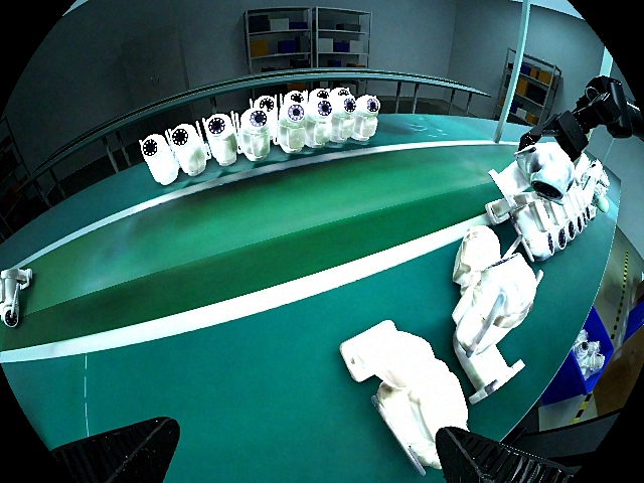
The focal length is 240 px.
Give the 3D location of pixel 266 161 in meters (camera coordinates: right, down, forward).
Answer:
(-0.175, -0.251, 0.702)

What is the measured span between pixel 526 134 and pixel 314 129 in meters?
0.582

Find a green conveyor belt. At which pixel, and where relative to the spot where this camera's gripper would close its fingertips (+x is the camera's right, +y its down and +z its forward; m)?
(246, 232), offset (-0.156, -0.082, 0.412)

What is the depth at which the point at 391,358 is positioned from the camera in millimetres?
213

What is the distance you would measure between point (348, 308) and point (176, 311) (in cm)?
30.3

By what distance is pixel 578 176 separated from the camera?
26.72 inches

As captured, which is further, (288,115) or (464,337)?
(288,115)

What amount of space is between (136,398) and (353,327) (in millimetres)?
381

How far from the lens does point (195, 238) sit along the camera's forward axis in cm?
47.6

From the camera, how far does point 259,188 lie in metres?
0.601

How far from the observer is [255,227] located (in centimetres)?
49.8

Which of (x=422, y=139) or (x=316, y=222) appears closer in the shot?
(x=316, y=222)

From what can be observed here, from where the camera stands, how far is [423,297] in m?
0.379

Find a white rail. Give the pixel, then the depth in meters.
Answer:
(352,271), 0.419 meters

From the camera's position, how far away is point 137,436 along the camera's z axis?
0.131 ft

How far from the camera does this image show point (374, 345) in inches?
9.96

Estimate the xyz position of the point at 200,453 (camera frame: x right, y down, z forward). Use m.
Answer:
(-0.165, 0.289, 0.200)

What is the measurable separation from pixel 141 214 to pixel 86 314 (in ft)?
1.068

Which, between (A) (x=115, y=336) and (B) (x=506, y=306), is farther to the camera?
(A) (x=115, y=336)
